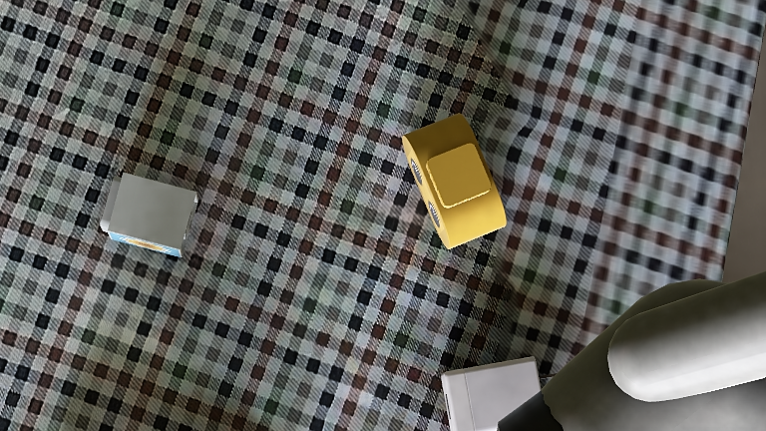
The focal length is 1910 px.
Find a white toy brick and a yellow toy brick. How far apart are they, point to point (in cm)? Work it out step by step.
White toy brick: pixel (164, 206), depth ≈ 97.3 cm
Yellow toy brick: pixel (459, 185), depth ≈ 97.5 cm
Difference across the image ≈ 15.1 cm
Depth difference = 97.5 - 97.3 = 0.2 cm
Straight-line distance = sqrt(difference across the image^2 + depth difference^2) = sqrt(15.1^2 + 0.2^2) = 15.1 cm
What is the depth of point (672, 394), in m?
0.646
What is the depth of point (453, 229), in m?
0.980
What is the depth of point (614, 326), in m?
0.678
